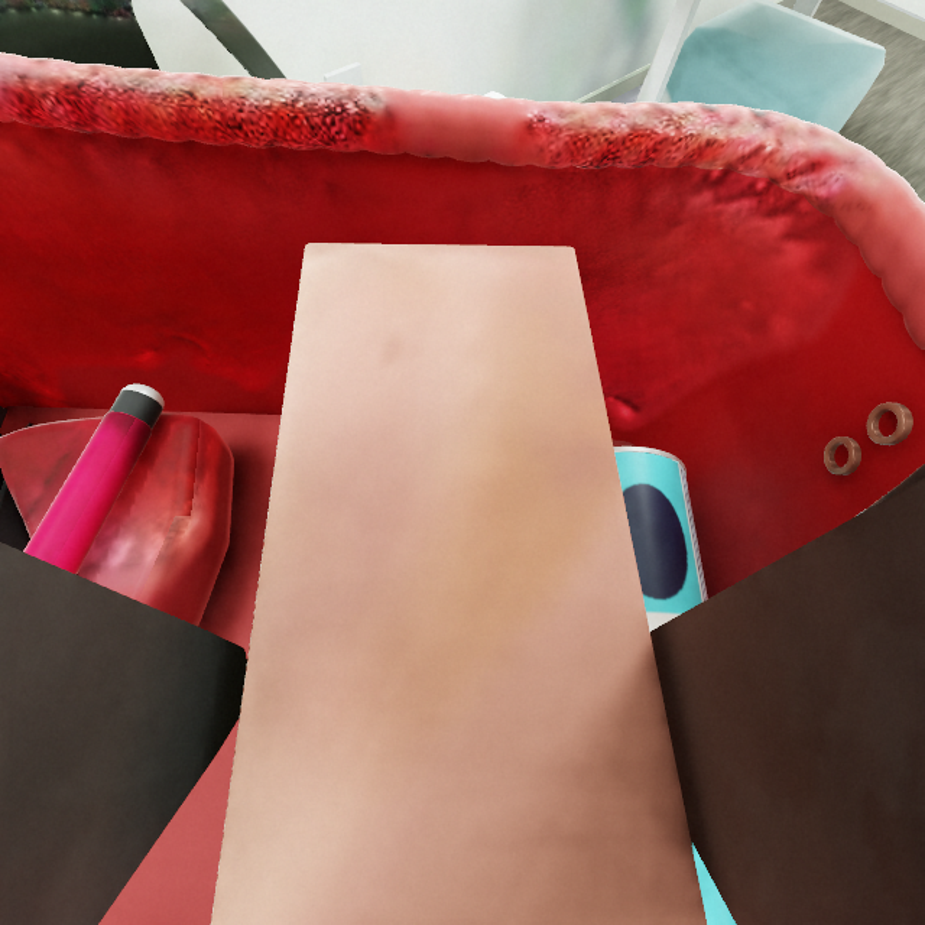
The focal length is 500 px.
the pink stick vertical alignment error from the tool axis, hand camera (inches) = up 0.6
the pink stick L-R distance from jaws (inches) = left 5.1
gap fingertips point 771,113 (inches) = 6.7
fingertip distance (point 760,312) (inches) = 6.4
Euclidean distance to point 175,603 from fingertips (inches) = 5.5
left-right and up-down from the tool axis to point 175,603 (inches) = left 4.1 / down 1.2
